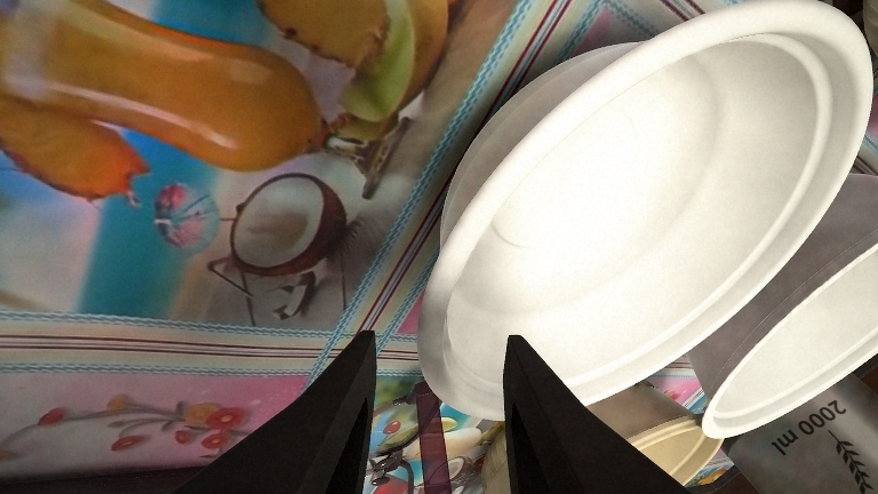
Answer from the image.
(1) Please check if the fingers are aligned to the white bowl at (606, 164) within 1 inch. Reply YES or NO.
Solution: NO.
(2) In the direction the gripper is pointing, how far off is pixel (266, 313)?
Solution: Approx. 1.3 inches.
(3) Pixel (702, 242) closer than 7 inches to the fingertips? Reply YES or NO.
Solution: YES.
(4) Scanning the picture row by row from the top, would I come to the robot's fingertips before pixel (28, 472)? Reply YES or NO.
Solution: YES.
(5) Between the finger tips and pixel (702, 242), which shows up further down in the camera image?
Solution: The finger tips.
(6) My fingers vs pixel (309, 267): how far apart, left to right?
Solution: 1.5 inches to the left.
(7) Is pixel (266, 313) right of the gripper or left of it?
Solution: Left.
